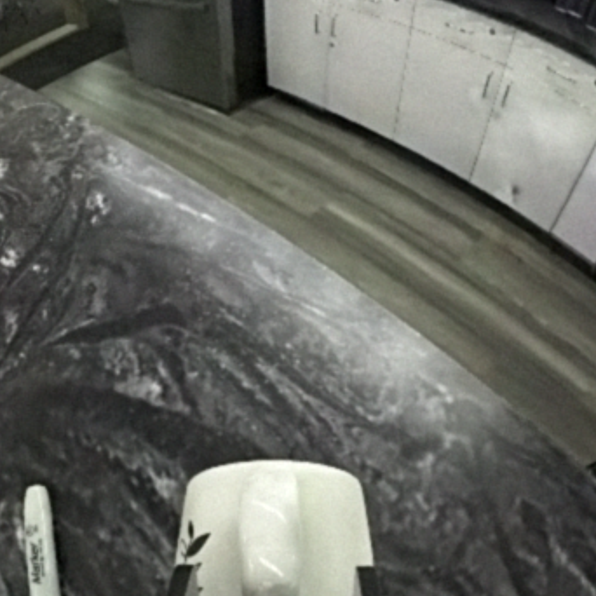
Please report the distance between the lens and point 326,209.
73.2 in

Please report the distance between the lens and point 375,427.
11.3 in

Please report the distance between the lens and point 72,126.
20.7 in

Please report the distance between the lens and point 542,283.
65.4 in

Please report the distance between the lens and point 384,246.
68.5 in

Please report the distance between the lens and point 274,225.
70.8 in

